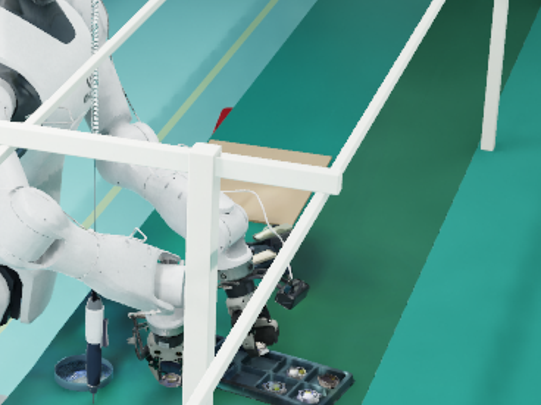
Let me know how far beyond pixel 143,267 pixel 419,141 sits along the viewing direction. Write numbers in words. One hundred forty-one centimetres
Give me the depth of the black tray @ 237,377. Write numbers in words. Three hundred sixty-nine centimetres
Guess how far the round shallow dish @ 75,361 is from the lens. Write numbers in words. Three hundred seventy-two centimetres
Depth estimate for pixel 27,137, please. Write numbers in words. Two hundred twenty-two centimetres
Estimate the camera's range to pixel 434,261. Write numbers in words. Four hundred eighteen centimetres
